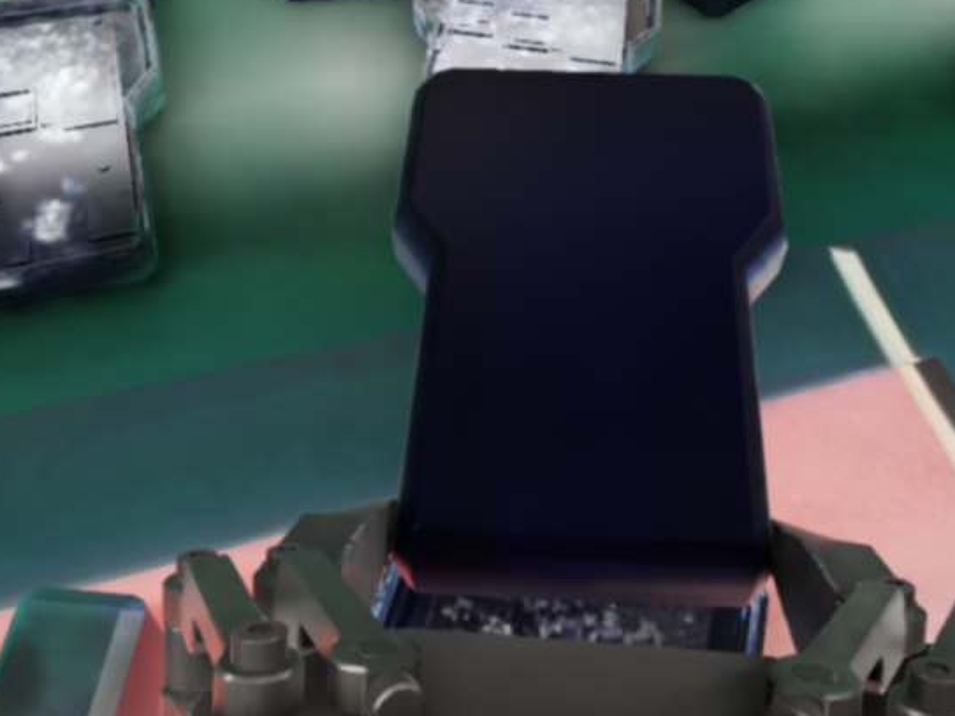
I need the approach-axis distance from the fingertips to the dark circuit board near <4, 159>. (in centimeters) Roughly is fine. Answer in a sentence.

The fingertips would come level with the dark circuit board near <4, 159> after a forward move of 14 cm.

You're trying to reach the dark circuit board near <4, 159>. Move left or right? Answer in a sentence.

Aligning the TCP with the dark circuit board near <4, 159> requires a shift to the left.

in gripper frame, up/down to the dark circuit board near <4, 159> (centimeters)? Roughly is fine. Answer in a sentence.

To bring the jaws onto the dark circuit board near <4, 159> vertically in the wrist view, the gripper should travel 8 cm up.

